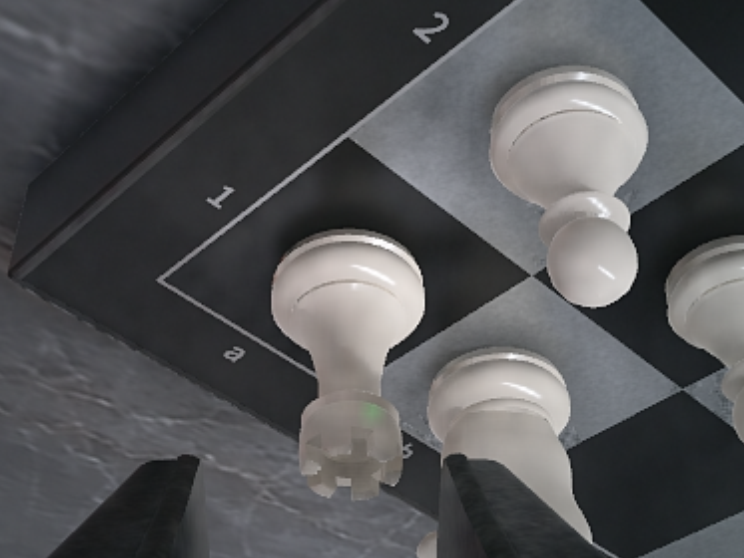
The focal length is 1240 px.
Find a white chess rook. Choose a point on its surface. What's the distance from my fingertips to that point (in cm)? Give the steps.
Where the fingertips would meet: at (323, 527), depth ≈ 12.7 cm
White chess rook: at (326, 274), depth ≈ 14.0 cm
Forward = object depth − fingertip depth = 14.0 − 12.7 = 1.3 cm
Right of the fingertips ≈ 0.0 cm
Down from the fingertips ≈ -2.6 cm
Distance = √(forward² + right² + down²) = √(1.3² + 0.0² + (-2.6)²) = 2.9 cm
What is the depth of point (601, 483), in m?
0.18
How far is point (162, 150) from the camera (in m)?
0.14
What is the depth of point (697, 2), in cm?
12.0
